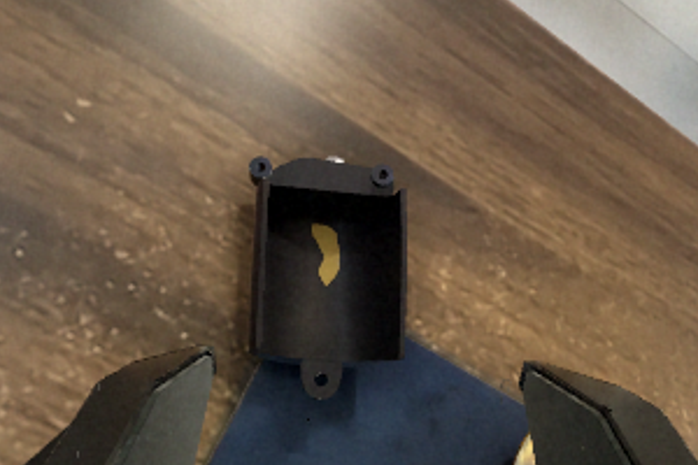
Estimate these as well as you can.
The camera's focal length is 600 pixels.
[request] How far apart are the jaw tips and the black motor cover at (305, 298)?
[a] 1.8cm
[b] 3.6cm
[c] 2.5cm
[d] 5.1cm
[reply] d
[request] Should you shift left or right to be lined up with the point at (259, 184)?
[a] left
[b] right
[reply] a
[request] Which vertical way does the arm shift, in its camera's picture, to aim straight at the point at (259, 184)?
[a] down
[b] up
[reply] b
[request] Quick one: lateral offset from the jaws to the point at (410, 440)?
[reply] 1.4cm right.
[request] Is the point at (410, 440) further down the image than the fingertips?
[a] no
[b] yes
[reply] b
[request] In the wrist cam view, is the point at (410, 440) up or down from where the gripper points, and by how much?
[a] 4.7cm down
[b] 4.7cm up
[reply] a
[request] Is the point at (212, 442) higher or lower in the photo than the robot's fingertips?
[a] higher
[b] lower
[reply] b
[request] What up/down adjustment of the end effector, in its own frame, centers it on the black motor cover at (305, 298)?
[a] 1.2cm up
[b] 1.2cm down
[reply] b
